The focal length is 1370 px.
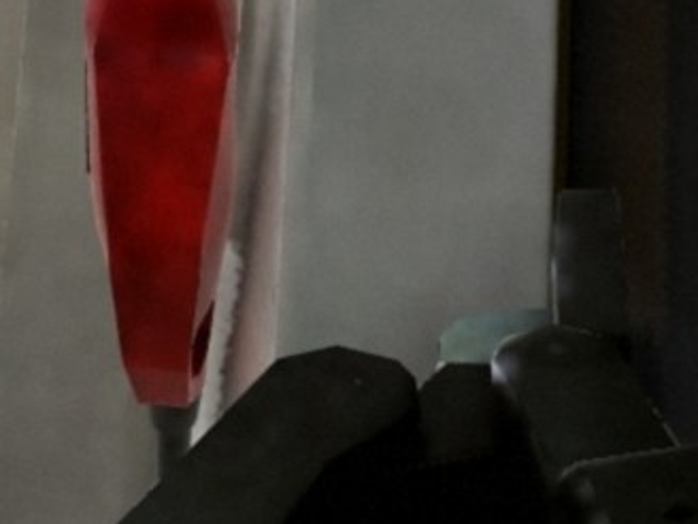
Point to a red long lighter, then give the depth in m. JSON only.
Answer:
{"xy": [145, 56], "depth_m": 0.231}

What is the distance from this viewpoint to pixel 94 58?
23.2cm

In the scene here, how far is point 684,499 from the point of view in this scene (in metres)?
0.095

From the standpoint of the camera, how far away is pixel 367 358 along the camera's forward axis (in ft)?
0.405

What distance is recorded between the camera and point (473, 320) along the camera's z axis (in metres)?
0.140

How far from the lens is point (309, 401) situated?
11.7cm

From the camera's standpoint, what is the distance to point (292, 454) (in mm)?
110

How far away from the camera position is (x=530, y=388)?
117 millimetres

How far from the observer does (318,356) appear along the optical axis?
124mm
